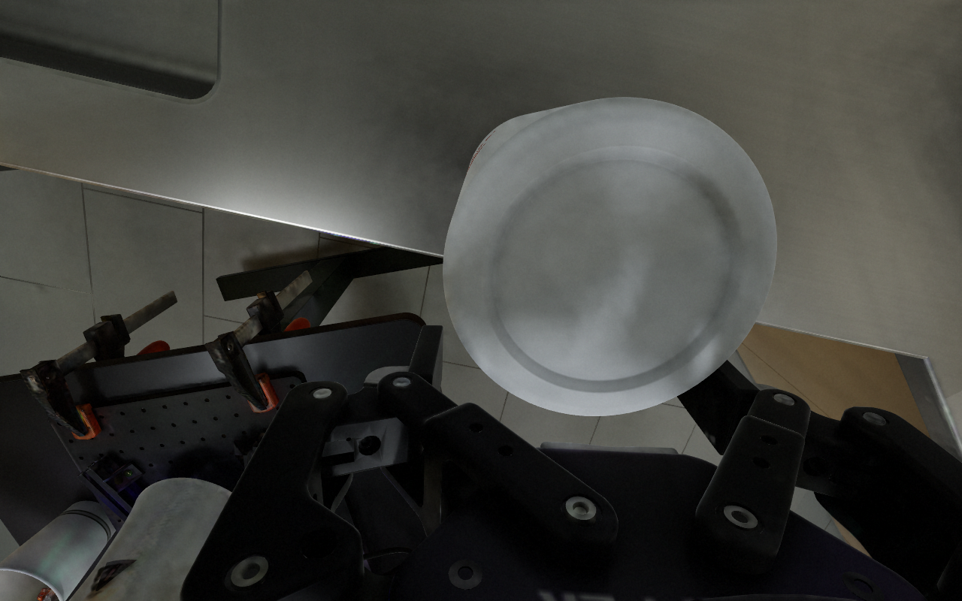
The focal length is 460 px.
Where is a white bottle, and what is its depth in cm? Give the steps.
Location: (637, 264)
Edges: (444, 289), (775, 223)
Apparent span = sqrt((775 - 444)^2 + (289 - 223)^2) = 338 px
Physical span ≈ 8.6 cm
Depth = focal length * physical span / apparent span = 460 * 8.6 / 338 = 11.7 cm
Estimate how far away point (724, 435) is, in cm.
13.0
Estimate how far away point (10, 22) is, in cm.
51.8
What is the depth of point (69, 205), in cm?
119.9
